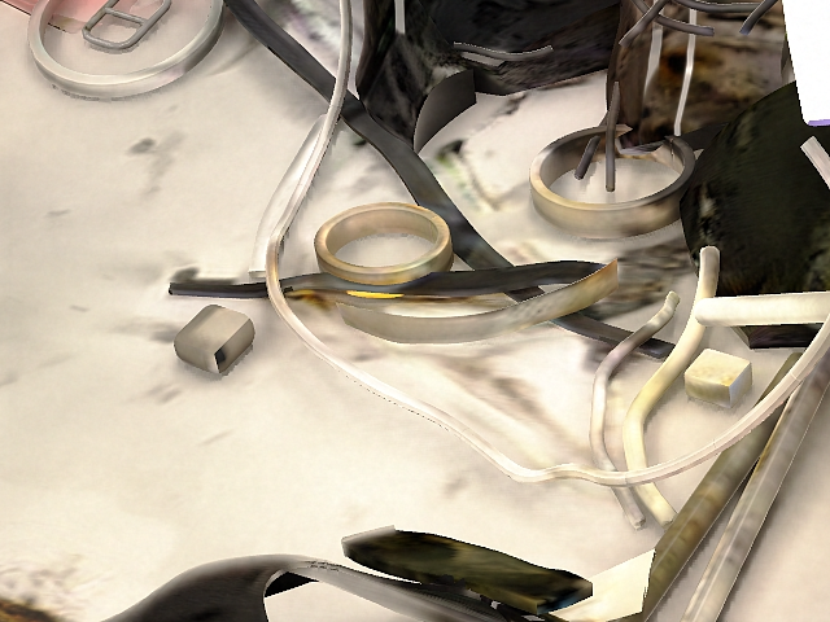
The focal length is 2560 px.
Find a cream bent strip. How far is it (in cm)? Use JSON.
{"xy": [637, 415], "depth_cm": 78.1}
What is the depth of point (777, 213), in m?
0.830
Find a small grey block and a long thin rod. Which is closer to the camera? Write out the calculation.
Small grey block: at (210, 337), depth: about 82.8 cm
Long thin rod: at (772, 463), depth: about 74.9 cm
Depths: 74.9 < 82.8
Answer: long thin rod
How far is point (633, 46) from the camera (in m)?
0.896
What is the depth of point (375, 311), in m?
0.833
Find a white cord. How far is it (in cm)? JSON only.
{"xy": [272, 283], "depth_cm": 83.5}
